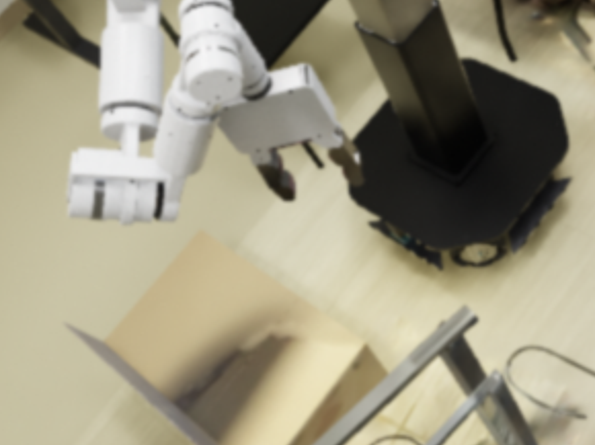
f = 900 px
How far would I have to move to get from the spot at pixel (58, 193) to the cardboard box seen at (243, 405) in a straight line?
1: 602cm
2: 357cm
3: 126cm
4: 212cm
3
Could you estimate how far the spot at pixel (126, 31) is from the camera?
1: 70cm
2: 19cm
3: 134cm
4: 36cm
3
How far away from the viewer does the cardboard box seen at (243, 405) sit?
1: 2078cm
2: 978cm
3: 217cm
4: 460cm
3
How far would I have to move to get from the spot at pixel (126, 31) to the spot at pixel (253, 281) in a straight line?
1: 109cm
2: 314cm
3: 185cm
1
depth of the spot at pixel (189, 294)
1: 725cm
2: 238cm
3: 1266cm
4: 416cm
2
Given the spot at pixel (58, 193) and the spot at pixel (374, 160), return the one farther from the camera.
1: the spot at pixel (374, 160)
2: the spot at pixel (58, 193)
2
